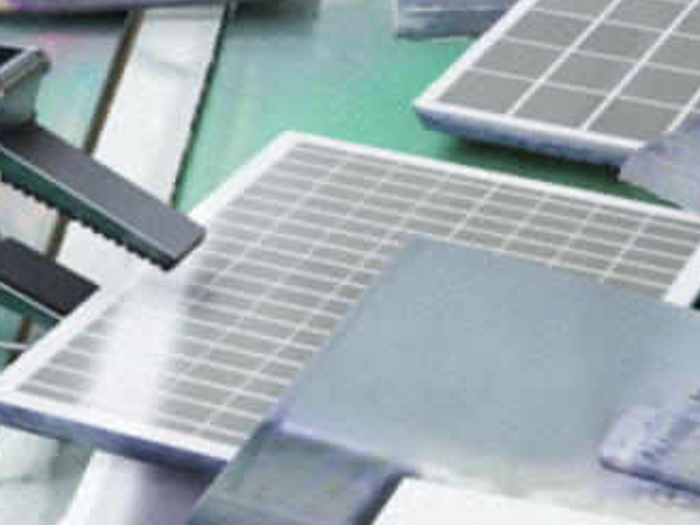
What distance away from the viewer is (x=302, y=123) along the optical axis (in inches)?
34.40

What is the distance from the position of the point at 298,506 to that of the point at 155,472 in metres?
0.07

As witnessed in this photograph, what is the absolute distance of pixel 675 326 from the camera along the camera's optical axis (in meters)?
0.67

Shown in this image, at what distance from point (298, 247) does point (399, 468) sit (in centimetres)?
15.4

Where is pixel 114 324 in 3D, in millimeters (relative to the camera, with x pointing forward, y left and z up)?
(681, 72, -19)

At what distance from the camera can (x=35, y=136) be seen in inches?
27.67

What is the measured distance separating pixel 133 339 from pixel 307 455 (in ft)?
0.34

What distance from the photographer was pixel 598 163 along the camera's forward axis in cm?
81.2

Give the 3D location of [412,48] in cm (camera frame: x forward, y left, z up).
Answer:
(93.1, -2.6, 9.0)

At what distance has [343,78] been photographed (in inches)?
35.75

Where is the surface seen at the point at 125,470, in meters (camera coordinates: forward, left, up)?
(0.628, 0.063, -0.059)

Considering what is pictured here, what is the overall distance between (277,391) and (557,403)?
83 millimetres

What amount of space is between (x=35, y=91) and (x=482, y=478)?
207 millimetres

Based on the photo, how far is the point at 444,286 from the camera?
674 millimetres

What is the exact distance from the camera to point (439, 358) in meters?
0.64

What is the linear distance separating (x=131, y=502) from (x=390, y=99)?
315mm

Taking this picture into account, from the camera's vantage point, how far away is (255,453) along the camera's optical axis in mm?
588

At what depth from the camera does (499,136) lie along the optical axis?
0.82 meters
